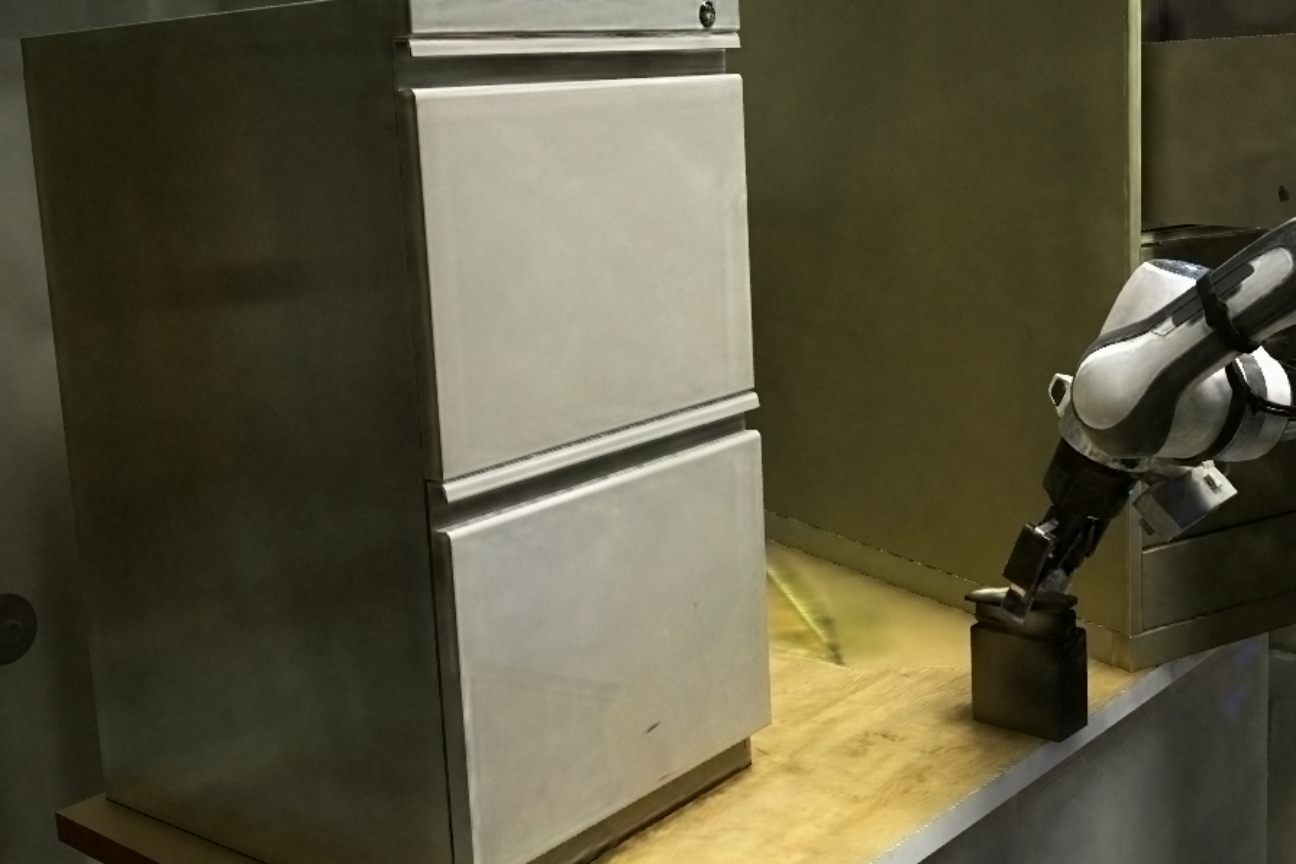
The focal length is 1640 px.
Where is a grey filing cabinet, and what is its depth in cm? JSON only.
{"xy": [312, 258], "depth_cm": 118.2}
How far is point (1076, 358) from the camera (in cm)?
165.7
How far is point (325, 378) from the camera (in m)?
1.20
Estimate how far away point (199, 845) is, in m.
1.39
